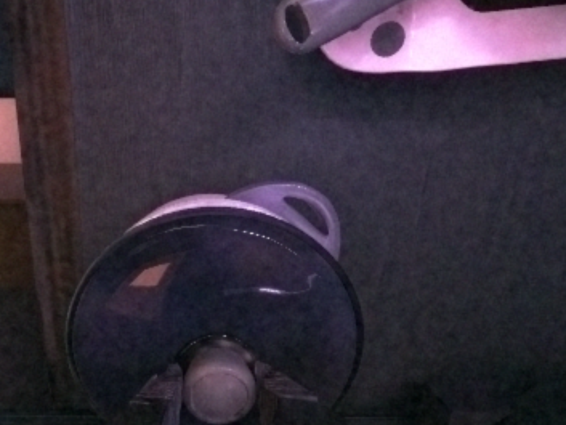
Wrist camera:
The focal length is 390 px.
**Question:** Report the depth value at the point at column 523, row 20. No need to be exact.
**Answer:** Estimated at 8 in.

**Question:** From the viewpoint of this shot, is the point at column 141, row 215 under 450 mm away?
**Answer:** Yes

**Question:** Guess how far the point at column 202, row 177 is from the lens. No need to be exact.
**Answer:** 8 in, roughly.

